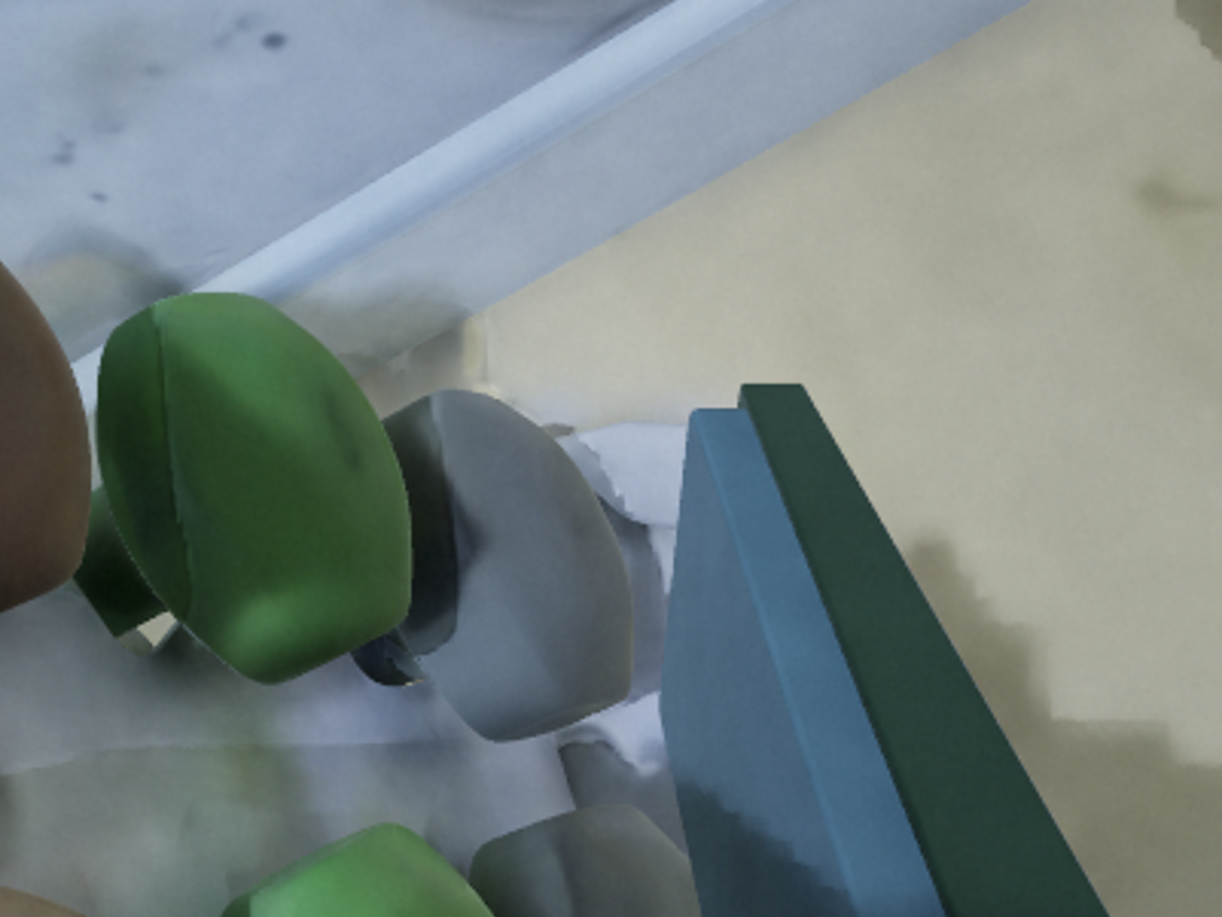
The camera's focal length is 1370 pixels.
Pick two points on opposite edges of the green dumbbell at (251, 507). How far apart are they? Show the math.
Physical span ≈ 7.4 cm
Endpoints: (232, 669), (275, 308)
Apparent span = sqrt((275 - 232)^2 + (669 - 308)^2) = 364 px
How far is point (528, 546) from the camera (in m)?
0.325
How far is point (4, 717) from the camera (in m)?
0.227
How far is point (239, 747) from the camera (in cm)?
27.9
